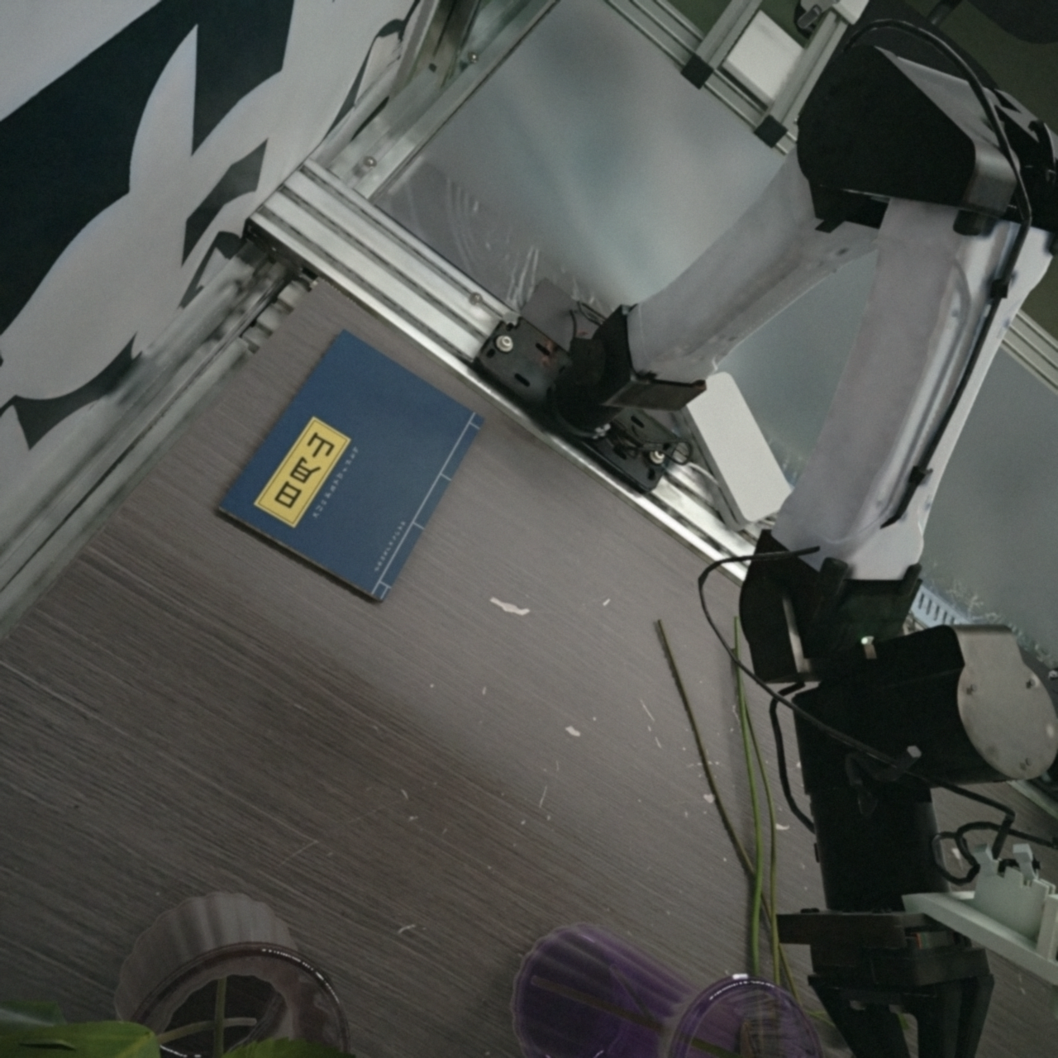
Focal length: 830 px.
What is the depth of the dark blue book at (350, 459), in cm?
64.0
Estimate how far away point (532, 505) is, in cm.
72.0
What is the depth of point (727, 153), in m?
0.957
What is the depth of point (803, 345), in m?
0.911
